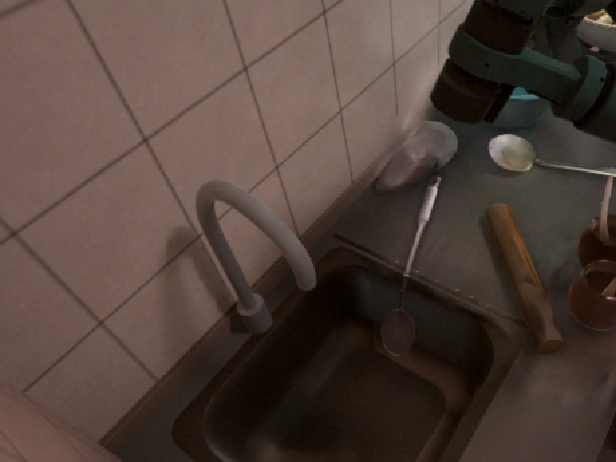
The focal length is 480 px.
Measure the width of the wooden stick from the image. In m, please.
0.041 m.

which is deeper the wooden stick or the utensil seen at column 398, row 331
The utensil.

